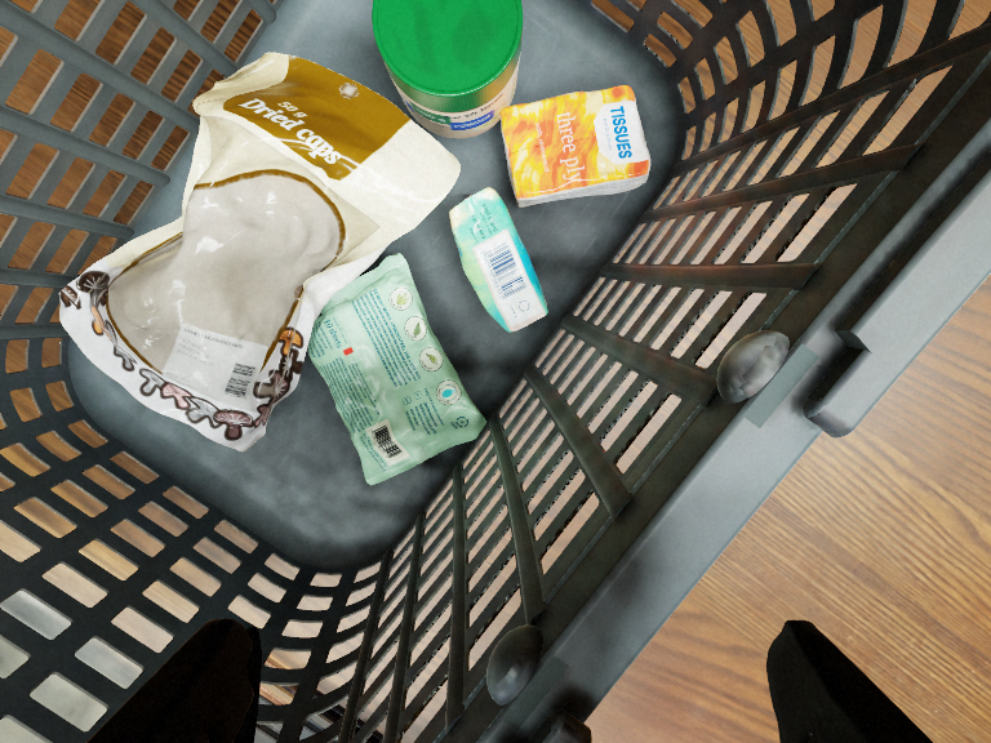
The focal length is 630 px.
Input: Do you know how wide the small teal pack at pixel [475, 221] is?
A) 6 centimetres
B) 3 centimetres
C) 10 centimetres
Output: B) 3 centimetres
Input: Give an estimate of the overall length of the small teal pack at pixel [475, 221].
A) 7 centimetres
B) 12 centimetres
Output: A) 7 centimetres
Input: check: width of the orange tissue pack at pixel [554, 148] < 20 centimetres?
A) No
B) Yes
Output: B) Yes
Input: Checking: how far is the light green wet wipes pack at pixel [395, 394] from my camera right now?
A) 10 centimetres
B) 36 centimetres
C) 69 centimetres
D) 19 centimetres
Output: B) 36 centimetres
